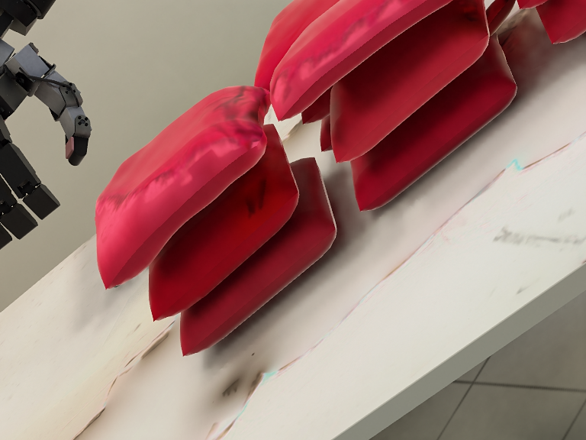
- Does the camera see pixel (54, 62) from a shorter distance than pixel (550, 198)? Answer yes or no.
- No
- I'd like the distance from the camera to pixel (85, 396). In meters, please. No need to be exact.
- About 1.5 metres
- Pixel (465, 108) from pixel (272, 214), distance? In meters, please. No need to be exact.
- About 0.2 metres
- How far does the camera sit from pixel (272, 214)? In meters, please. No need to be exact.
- About 1.3 metres
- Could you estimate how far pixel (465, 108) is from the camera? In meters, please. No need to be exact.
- About 1.3 metres
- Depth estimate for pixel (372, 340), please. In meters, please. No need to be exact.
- About 1.2 metres
